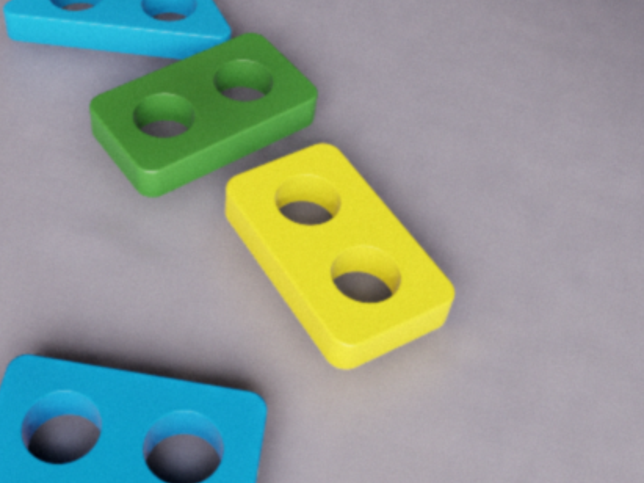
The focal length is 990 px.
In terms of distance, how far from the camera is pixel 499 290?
0.195 meters

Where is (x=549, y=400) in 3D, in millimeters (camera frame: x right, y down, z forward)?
(40, 28, 181)

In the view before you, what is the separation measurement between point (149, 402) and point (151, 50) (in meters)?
0.094

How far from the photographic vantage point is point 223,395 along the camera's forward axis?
0.537 ft

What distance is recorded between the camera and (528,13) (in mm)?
249

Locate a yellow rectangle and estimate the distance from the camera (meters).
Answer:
(301,268), 0.182 meters

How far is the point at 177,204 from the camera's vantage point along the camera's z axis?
0.653 ft

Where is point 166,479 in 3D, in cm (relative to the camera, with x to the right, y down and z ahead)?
(-2.6, 3.9, 16.3)

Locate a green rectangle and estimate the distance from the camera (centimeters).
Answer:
(218, 121), 20.3 centimeters

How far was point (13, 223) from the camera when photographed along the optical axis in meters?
0.192

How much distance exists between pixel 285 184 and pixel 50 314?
5.2 cm

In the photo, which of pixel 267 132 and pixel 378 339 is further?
pixel 267 132

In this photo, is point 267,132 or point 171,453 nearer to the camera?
point 171,453

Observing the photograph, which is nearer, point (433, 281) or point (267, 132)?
point (433, 281)

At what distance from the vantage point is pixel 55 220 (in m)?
0.193

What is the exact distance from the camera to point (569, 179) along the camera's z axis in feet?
0.705

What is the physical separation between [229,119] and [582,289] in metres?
0.077

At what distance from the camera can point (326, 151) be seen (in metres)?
0.201

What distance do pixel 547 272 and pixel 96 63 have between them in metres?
0.109
